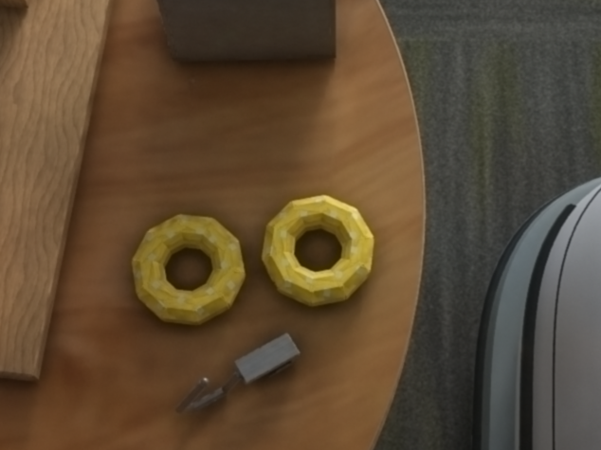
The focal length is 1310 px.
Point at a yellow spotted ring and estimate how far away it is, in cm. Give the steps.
Position in the image: (204, 232)
Edges: (137, 296), (238, 243)
Size in pixels = sqrt((238 - 137)**2 + (296 - 243)**2) = 114 px
Real size ~ 5.6 cm
Depth = focal length * real size / size in pixels = 1310 * 5.6 / 114 = 64.4 cm
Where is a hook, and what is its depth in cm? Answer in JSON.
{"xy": [254, 367], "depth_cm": 62.3}
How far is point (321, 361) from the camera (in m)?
0.641
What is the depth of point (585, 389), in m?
1.068
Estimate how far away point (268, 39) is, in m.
0.684
